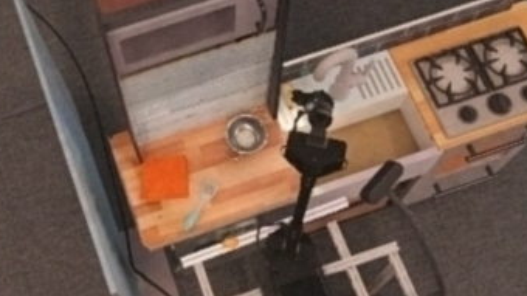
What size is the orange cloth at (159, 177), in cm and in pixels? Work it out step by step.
Actual span ≈ 10.2 cm
Edges: (142, 179), (187, 176)
Span in pixels = √((187 − 142)² + (179 − 176)²) = 45 px
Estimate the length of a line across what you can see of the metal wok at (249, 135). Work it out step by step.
Actual span ≈ 9.6 cm
Edges: (226, 139), (267, 133)
Span in pixels = √((267 − 226)² + (139 − 133)²) = 41 px
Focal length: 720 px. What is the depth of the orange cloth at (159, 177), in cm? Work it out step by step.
Distance from the camera = focal length × actual span / span in pixels = 720 × 10.2 / 45 = 163.2 cm
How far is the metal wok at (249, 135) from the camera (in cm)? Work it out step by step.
Distance from the camera = focal length × actual span / span in pixels = 720 × 9.6 / 41 = 168.6 cm
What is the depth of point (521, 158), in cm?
216.8
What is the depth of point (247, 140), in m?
1.68
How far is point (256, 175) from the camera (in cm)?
164.8
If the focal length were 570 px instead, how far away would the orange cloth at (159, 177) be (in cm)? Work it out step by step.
Distance from the camera = focal length × actual span / span in pixels = 570 × 10.2 / 45 = 129.2 cm
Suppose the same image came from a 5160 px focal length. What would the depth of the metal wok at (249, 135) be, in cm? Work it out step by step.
Distance from the camera = focal length × actual span / span in pixels = 5160 × 9.6 / 41 = 1208.2 cm
